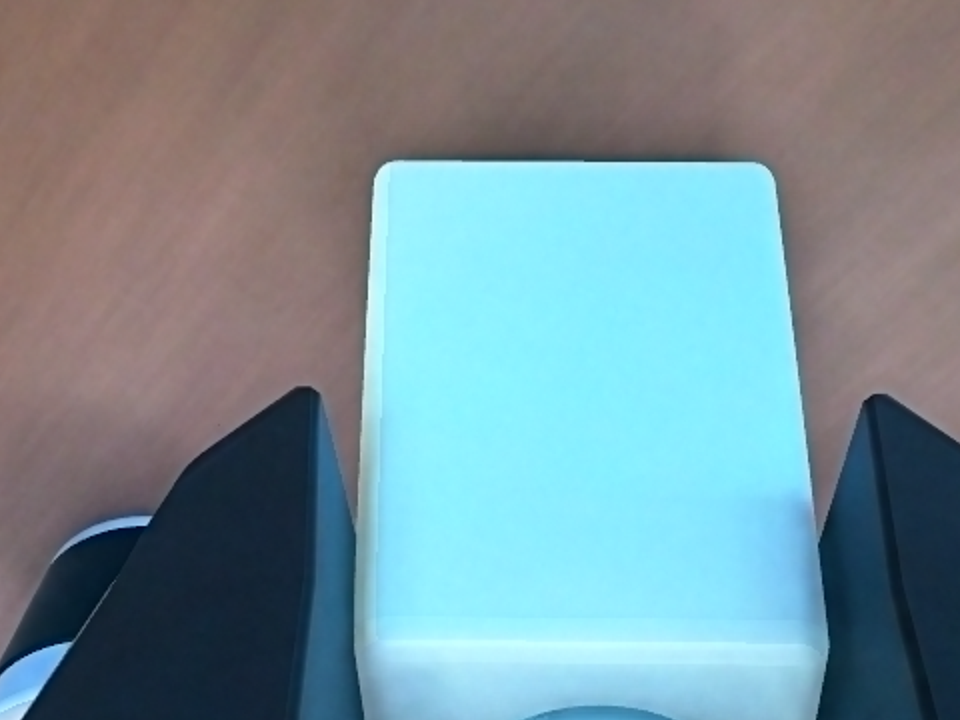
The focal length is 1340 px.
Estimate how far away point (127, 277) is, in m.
0.142
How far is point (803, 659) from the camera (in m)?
0.080
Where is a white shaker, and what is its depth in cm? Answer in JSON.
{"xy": [669, 527], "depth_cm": 8.6}
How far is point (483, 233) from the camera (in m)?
0.112
